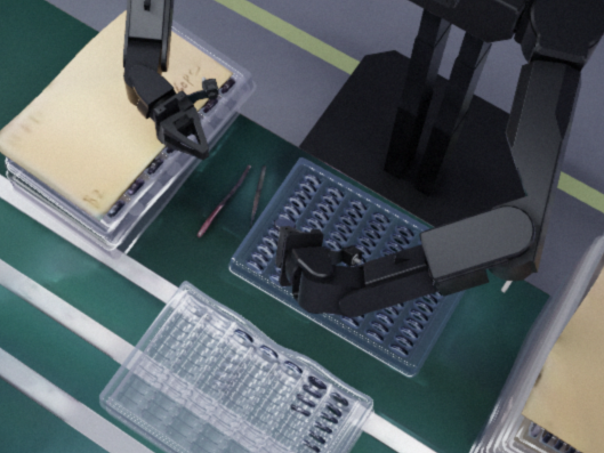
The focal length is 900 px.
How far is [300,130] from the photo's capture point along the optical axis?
2.760 metres

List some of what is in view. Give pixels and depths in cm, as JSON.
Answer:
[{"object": "clear tray", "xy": [210, 395], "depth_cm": 164.4}]

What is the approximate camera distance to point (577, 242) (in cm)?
263.4

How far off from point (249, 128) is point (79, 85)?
369 millimetres

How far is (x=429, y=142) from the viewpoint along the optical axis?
2.169 m

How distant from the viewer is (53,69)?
6.457 ft

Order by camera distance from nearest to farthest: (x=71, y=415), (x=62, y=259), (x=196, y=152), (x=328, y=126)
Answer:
(x=196, y=152) → (x=71, y=415) → (x=62, y=259) → (x=328, y=126)

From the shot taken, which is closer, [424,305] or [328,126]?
[424,305]

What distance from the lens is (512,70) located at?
2.846 metres

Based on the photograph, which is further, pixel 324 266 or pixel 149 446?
pixel 149 446

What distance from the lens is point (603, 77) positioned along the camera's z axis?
284.0 centimetres

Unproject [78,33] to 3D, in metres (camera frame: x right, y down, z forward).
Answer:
(-0.492, -0.424, 2.001)

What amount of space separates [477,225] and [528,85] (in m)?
0.246

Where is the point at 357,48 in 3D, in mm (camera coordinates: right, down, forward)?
(177, -564, 2869)

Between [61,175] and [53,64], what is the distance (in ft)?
1.360

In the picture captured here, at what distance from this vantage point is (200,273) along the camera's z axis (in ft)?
5.906

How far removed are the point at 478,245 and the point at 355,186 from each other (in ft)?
1.868

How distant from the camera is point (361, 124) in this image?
2.493 meters
